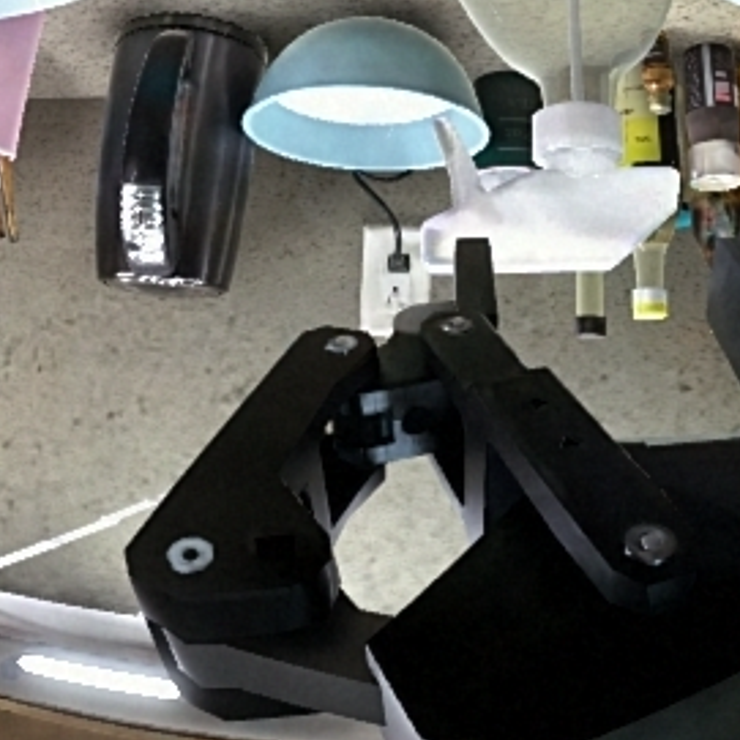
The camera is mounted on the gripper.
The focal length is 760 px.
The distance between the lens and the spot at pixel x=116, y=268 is 621mm.
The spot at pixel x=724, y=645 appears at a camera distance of 69mm.
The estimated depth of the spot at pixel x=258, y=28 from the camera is 638mm.
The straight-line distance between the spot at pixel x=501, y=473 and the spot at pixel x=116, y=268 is 576mm.
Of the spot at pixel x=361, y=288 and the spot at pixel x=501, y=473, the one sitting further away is the spot at pixel x=361, y=288.
